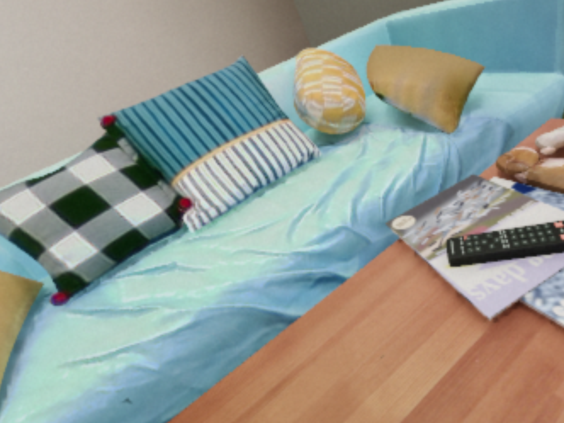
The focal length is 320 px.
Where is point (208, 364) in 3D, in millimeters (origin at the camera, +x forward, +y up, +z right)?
(609, -279, -117)

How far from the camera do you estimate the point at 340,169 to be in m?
0.900

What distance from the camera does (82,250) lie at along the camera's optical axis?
37.96 inches

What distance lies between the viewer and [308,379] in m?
0.371

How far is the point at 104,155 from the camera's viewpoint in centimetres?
112.6

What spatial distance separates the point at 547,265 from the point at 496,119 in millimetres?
612

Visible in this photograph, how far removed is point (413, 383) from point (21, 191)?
113.2 centimetres

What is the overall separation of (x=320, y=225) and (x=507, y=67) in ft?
2.904

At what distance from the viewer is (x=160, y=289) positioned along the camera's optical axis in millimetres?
798

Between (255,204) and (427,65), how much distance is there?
635mm

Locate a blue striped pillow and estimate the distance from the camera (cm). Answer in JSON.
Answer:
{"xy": [235, 152], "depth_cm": 98.8}

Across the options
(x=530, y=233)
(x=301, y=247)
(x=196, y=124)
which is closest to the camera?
(x=530, y=233)

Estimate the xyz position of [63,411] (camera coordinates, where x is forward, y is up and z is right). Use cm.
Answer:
(60.4, -32.7, -32.4)

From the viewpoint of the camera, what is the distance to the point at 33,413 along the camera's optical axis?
0.639m

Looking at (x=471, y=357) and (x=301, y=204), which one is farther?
(x=301, y=204)

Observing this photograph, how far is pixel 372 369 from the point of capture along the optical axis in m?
0.335

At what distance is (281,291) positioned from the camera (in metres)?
0.629

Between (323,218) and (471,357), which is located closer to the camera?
(471,357)
